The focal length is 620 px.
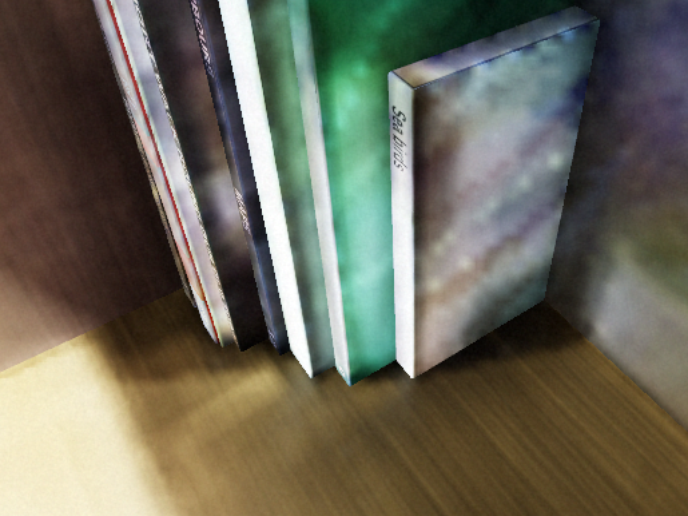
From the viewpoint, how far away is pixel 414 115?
10.04 inches

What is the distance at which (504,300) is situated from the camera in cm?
38.3

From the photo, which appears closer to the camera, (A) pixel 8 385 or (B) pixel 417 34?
(B) pixel 417 34

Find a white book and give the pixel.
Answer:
(255, 8)

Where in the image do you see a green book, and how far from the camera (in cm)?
[362,305], 33.3 cm

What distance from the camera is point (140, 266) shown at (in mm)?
387

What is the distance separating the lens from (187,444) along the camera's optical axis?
34.8 centimetres

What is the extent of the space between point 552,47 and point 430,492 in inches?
9.09

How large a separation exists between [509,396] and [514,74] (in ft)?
0.620

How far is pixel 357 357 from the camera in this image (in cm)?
35.8

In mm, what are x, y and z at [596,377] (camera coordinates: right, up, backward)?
(154, -73, -373)

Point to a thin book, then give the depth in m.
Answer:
(191, 223), 0.325 m

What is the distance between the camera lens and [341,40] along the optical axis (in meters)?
0.235

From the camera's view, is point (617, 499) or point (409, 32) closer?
point (409, 32)

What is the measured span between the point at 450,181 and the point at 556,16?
91 millimetres

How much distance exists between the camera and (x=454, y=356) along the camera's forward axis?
384 millimetres

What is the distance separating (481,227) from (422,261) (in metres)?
0.039

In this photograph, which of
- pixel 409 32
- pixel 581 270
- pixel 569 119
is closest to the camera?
pixel 409 32

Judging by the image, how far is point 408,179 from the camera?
27.8 centimetres

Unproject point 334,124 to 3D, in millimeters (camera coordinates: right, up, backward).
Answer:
(-4, 55, -255)
